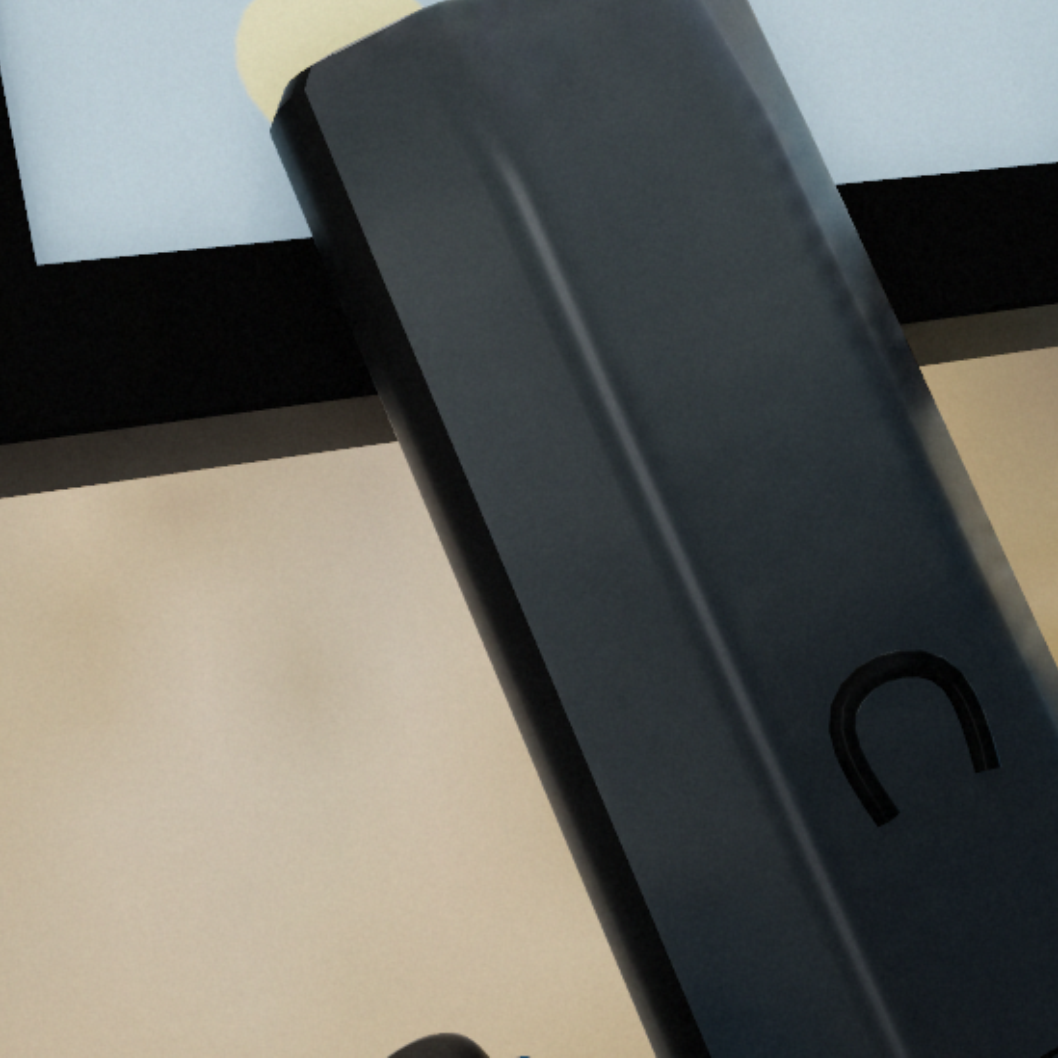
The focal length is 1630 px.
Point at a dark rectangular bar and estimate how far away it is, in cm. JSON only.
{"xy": [816, 783], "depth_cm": 12.0}
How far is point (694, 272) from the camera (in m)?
0.128
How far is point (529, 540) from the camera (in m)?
0.126
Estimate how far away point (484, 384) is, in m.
0.127
